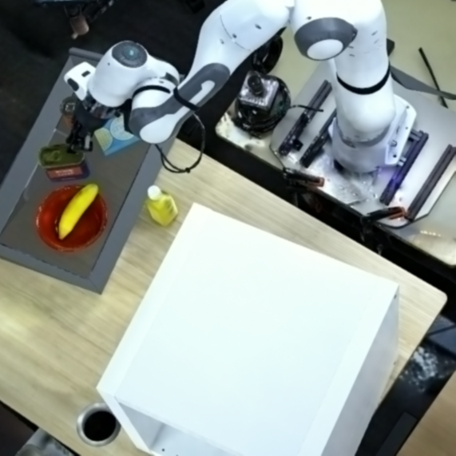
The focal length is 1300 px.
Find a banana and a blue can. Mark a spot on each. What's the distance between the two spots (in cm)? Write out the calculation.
Banana: pixel (86, 196), depth ≈ 283.6 cm
Blue can: pixel (52, 155), depth ≈ 288.5 cm
Difference in the image plane ≈ 12.2 cm
Depth difference = 288.5 - 283.6 = 4.9 cm
Straight-line distance = √(difference in the image plane² + depth difference²) = √(12.2² + 4.9²) = 13.1 cm
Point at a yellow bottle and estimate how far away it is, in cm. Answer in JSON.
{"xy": [166, 207], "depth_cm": 280.4}
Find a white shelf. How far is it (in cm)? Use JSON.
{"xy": [312, 376], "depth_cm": 225.1}
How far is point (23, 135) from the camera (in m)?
4.205
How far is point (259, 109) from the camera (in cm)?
315.2
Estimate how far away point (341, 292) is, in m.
2.308
